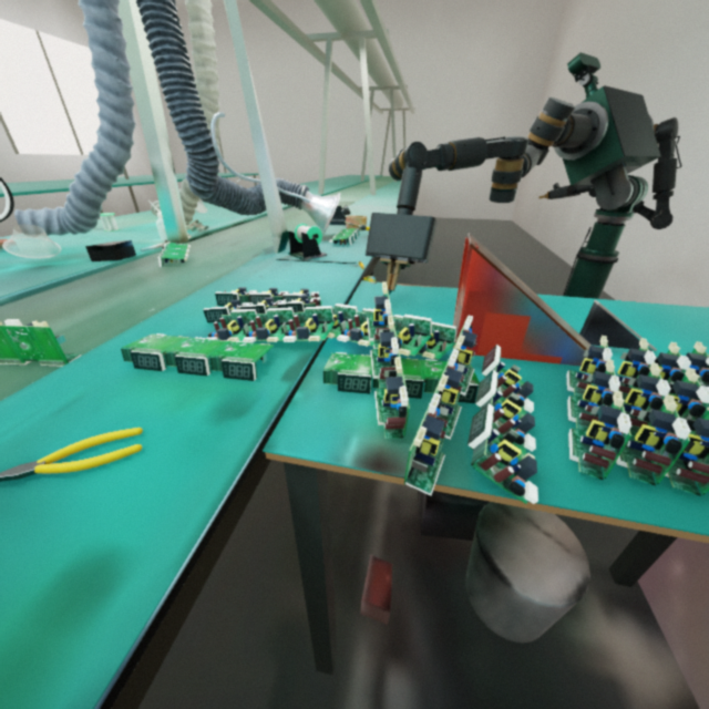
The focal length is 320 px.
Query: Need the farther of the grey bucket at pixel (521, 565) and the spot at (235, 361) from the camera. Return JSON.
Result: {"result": "grey bucket at pixel (521, 565)"}
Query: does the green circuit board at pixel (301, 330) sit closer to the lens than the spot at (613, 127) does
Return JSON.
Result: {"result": true}
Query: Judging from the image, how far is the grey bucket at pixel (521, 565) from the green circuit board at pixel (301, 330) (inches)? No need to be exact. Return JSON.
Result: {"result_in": 28}
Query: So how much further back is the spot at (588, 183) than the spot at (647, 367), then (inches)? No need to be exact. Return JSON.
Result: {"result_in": 34}
